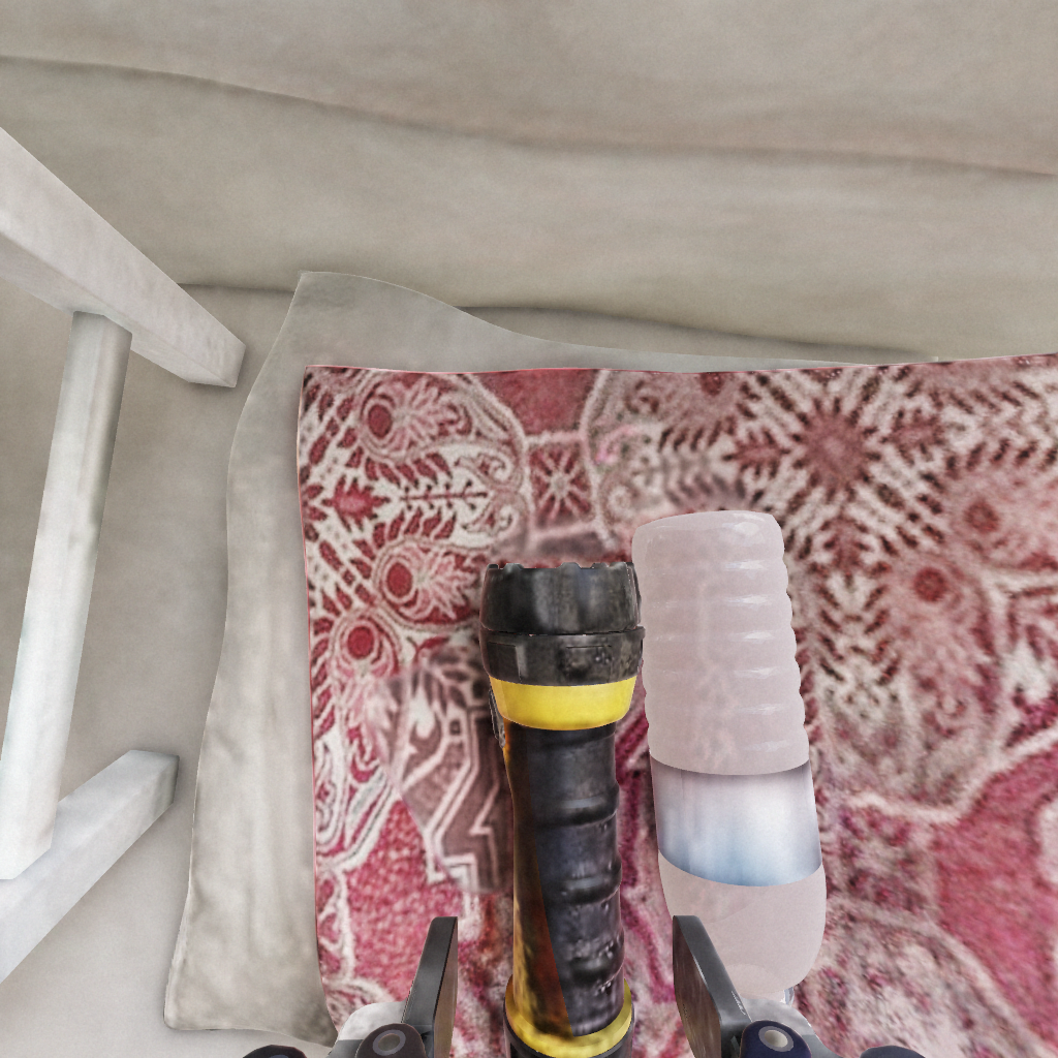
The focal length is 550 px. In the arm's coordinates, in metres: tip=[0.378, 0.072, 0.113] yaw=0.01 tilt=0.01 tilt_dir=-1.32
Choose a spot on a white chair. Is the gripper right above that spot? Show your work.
White chair: pixel (40, 889)
Going straight down, the gripper lands at: (553, 843)
Error right in the picture ≈ -0.203 m
Error up in the picture ≈ -0.024 m
Picture right, in the arm's axes = (cos(yaw), sin(yaw)) = (cos(0.01), sin(0.01)) = (1.000, 0.010)
Picture up, in the arm's axes = (-sin(yaw), cos(yaw)) = (-0.010, 1.000)
Move = error right · picture right + error up · picture up = -0.203 · (1.000, 0.010) + (-0.024) · (-0.010, 1.000) = (-0.203, -0.026) m
Goal = tip + move = (0.378, 0.072) + (-0.203, -0.026) = (0.175, 0.046) m
Distance to move = √((-0.203)² + (-0.026)²) = 0.205 m
Lined up (within 0.02 m)? 0.205 ≥ 0.02, so no
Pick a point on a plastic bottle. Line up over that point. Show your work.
Plastic bottle: pixel (691, 680)
Going straight down, the gripper lands at: (553, 843)
Error right in the picture ≈ 0.052 m
Error up in the picture ≈ 0.060 m
Picture right, in the arm's axes = (cos(yaw), sin(yaw)) = (cos(0.01), sin(0.01)) = (1.000, 0.010)
Picture up, in the arm's axes = (-sin(yaw), cos(yaw)) = (-0.010, 1.000)
Move = error right · picture right + error up · picture up = 0.052 · (1.000, 0.010) + 0.060 · (-0.010, 1.000) = (0.051, 0.061) m
Goal = tip + move = (0.378, 0.072) + (0.051, 0.061) = (0.429, 0.133) m
Distance to move = √(0.051² + 0.061²) = 0.080 m
Already lined up (within 0.02 m)? 0.080 ≥ 0.02, so no
